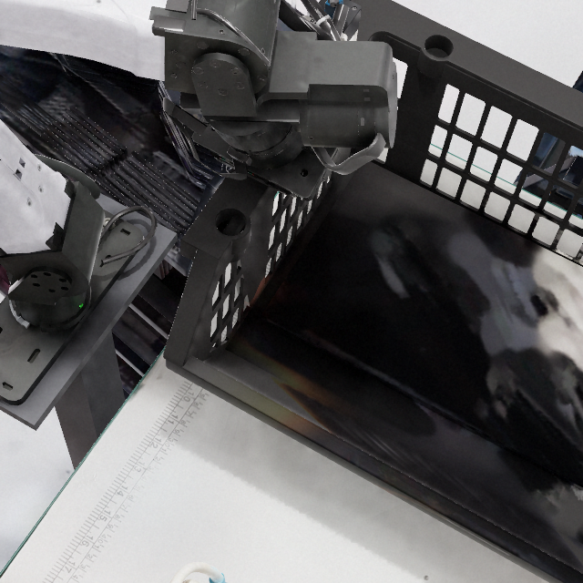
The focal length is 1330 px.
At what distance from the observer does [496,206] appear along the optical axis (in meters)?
1.258

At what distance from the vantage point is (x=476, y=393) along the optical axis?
112.5 centimetres

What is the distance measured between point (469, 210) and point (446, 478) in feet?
0.872

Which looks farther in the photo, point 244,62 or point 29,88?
point 29,88

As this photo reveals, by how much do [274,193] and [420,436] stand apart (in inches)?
9.60

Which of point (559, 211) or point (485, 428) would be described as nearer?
point (485, 428)

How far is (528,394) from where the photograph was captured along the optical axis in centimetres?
112.9

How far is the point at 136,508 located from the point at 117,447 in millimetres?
57

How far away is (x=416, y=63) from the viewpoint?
3.610 feet

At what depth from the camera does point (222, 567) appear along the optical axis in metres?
1.080

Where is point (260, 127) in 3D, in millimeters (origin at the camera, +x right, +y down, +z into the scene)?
(-20, -107, 864)

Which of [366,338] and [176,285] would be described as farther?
[176,285]

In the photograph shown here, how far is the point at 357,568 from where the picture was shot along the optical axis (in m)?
1.083

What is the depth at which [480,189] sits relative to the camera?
126.7 centimetres

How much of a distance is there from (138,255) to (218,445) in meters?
0.197

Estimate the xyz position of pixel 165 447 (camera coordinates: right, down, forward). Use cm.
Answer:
(-10.7, 13.3, 112.9)

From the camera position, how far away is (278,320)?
3.761ft
